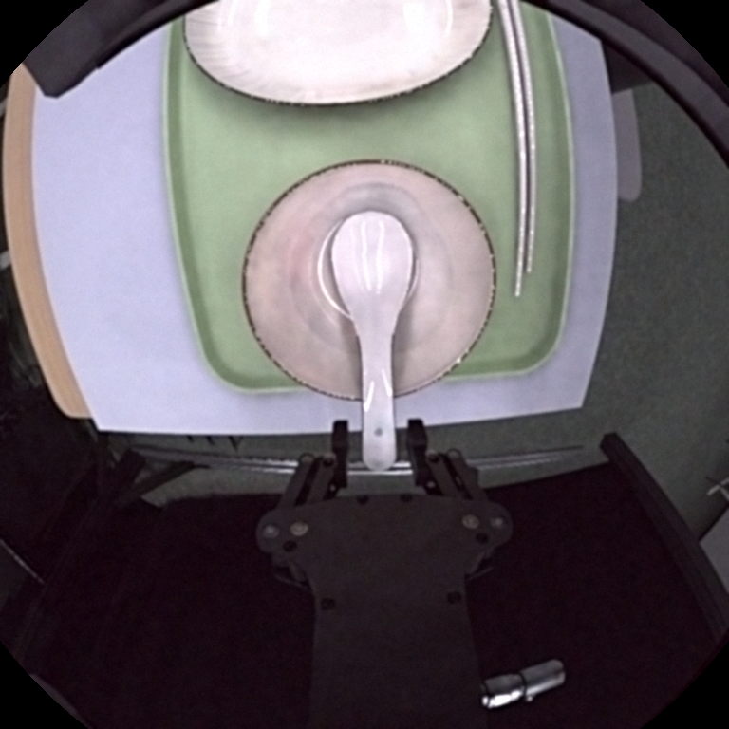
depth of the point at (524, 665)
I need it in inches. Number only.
18.7
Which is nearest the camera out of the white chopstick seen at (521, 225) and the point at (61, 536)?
white chopstick seen at (521, 225)
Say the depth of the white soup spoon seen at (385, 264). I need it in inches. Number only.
6.9
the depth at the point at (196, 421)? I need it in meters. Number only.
0.247
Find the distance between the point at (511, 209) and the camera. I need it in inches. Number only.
6.8
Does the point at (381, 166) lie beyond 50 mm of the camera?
yes
